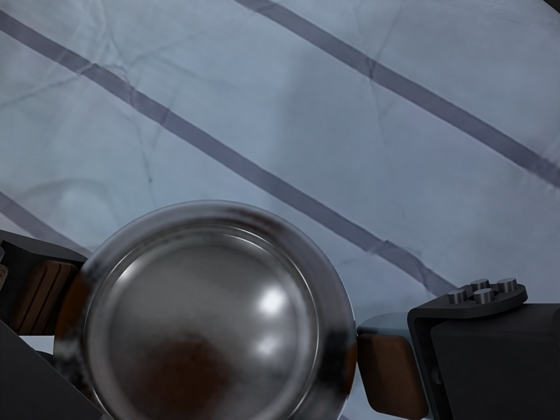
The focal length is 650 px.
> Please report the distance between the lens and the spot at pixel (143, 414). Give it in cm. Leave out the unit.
13.3
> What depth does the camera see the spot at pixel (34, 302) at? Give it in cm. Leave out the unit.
14.3
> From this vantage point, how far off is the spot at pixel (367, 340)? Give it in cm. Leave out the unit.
15.0
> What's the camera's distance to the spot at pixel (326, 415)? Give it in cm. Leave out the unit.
13.5
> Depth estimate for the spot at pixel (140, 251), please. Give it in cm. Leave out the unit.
14.5
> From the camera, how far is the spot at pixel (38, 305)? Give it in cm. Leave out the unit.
14.5
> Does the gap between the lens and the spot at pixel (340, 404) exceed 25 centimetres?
No
